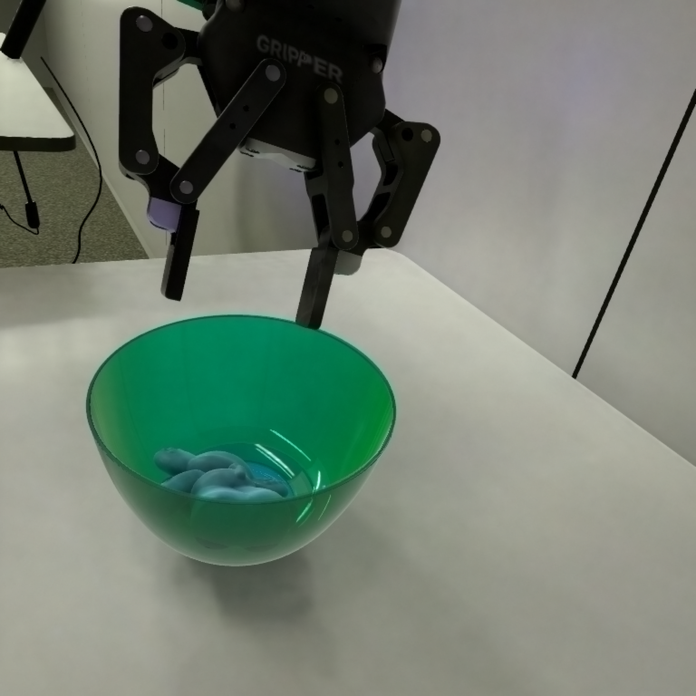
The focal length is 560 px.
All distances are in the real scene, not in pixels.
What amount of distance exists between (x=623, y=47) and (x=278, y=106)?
33.8cm

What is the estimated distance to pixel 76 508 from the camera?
1.003 feet

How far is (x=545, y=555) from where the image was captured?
0.329 metres

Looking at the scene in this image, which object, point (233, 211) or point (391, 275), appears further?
point (233, 211)

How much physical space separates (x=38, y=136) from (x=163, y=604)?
0.465 m

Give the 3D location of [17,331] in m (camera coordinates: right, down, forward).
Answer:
(-0.257, -0.013, 0.438)

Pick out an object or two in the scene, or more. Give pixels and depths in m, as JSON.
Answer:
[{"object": "green bowl", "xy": [249, 371], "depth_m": 0.357}]

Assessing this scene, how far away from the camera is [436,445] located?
0.399 m

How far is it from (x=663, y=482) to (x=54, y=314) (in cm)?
48.9

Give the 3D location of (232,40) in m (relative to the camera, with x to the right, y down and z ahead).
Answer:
(-0.046, -0.121, 0.222)

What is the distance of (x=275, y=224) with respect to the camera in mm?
1051

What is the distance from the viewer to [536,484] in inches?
14.98

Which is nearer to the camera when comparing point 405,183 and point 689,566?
point 405,183

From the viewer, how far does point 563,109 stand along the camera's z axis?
485 mm

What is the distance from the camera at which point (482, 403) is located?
1.485 ft

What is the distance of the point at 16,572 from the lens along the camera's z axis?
0.269 meters

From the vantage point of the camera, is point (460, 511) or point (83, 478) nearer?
point (83, 478)

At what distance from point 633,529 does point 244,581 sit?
9.69 inches
